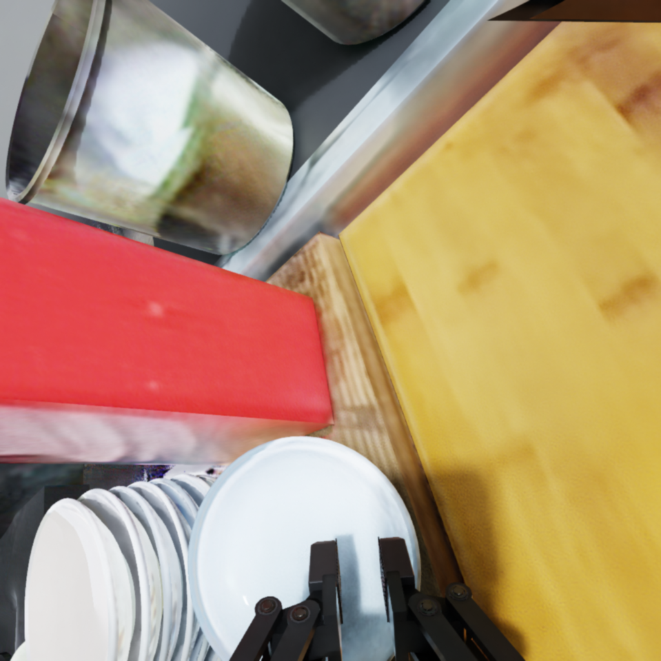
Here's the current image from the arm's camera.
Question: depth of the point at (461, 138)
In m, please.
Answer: 0.234

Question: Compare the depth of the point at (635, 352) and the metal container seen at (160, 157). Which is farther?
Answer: metal container seen at (160, 157)

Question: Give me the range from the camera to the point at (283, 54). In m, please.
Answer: 0.316

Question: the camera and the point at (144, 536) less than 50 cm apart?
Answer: yes

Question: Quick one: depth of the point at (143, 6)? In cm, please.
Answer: 22.3

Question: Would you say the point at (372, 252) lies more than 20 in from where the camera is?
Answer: no

